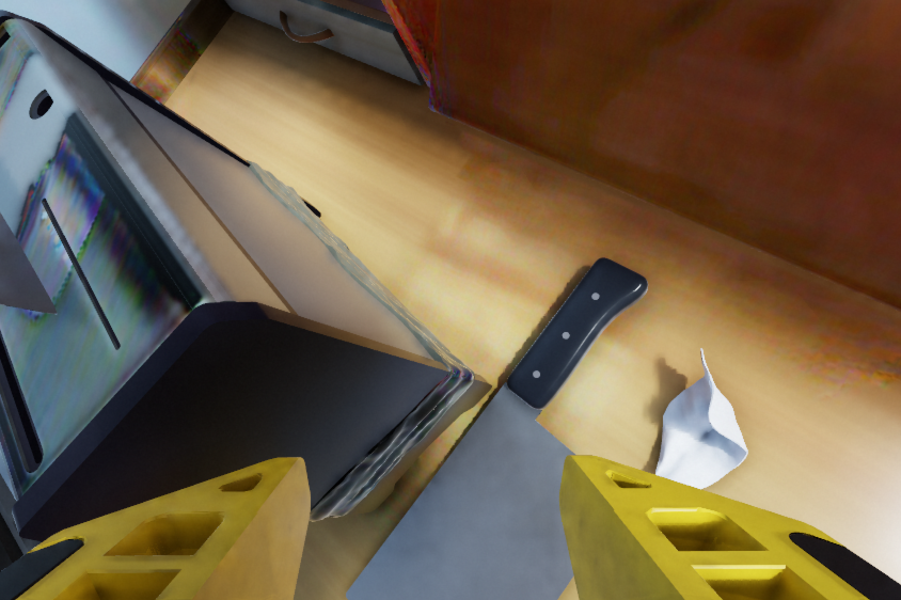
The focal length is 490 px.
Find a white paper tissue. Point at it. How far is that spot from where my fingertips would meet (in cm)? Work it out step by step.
Where the fingertips would meet: at (435, 478), depth ~ 9.4 cm
White paper tissue: at (712, 440), depth ~ 25.3 cm
Ahead = object depth - fingertip depth = 25.3 - 9.4 = 15.9 cm
Right of the fingertips ~ 14.5 cm
Down from the fingertips ~ 3.6 cm
Total distance = sqrt(ahead**2 + right**2 + down**2) = sqrt(15.9**2 + 14.5**2 + 3.6**2) = 21.8 cm
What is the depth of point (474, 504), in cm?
28.4
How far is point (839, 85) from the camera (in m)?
0.218
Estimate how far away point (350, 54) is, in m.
0.425
